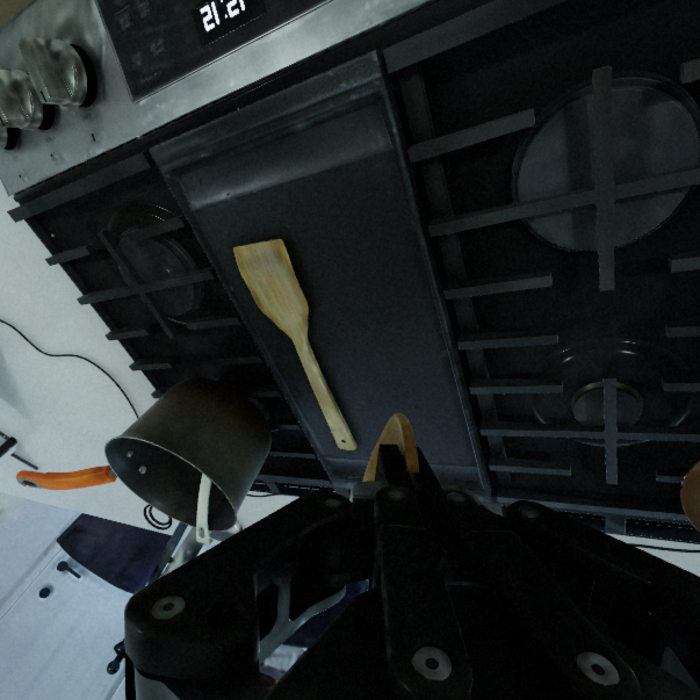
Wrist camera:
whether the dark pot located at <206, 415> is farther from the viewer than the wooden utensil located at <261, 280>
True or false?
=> true
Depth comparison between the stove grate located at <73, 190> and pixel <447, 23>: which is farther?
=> the stove grate located at <73, 190>
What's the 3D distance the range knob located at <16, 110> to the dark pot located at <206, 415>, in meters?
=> 0.363 meters
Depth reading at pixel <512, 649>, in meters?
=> 0.074 meters
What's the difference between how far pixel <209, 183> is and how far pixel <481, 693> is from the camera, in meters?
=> 0.349 meters
